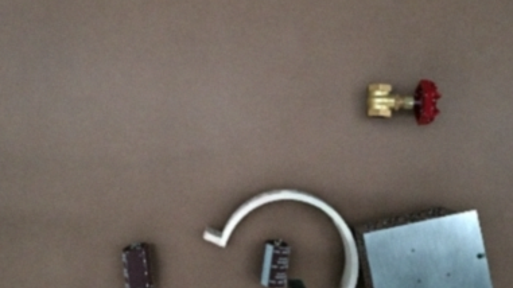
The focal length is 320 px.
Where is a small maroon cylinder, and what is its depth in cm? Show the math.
Pixel: (274, 250)
Endpoints: (271, 287), (277, 241)
Size in the image = √((277 - 271)² + (287 - 241)²) = 46 px
Actual size ≈ 5.0 cm
Distance from the camera = focal length × actual size / size in the image = 320 × 5.0 / 46 = 34.8 cm
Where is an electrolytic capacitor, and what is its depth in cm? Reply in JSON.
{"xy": [142, 264], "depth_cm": 35.1}
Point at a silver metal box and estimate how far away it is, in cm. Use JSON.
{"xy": [407, 259], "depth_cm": 34.5}
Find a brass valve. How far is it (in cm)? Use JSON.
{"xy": [379, 105], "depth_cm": 36.8}
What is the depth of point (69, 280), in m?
0.376
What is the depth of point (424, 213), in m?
0.372
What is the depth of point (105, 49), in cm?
38.9
